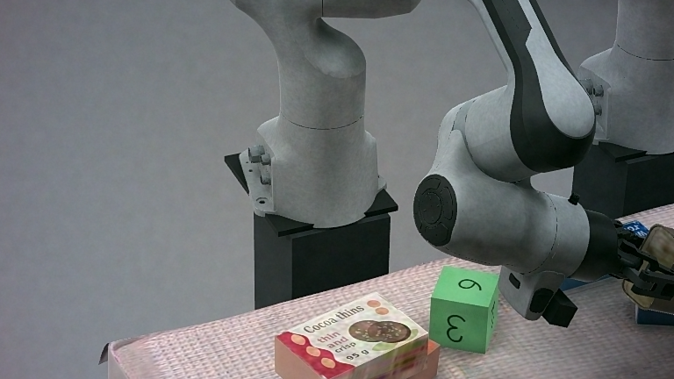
What is the distance between the camera and the green numbered cube at column 469, row 330, in feet? The green numbered cube at column 469, row 330 is at a depth of 7.4 feet.
Judging by depth only, is the surface at column 68, row 239 nearer to the viewer than the surface at column 267, row 204? True or false? False
Depth comparison between the surface at column 100, row 375 and the surface at column 362, row 145: which is farther? Looking at the surface at column 100, row 375 and the surface at column 362, row 145, the one further back is the surface at column 100, row 375.
What's the camera depth reading for the surface at column 407, row 360, in feet? Relative to the camera, the surface at column 407, row 360 sits at a depth of 7.0 feet.
Measure the surface at column 100, row 375 to the surface at column 458, row 274, straight line. Use feet. Measured in 3D, the distance from the surface at column 100, row 375 to the surface at column 458, row 274 is 4.1 feet.
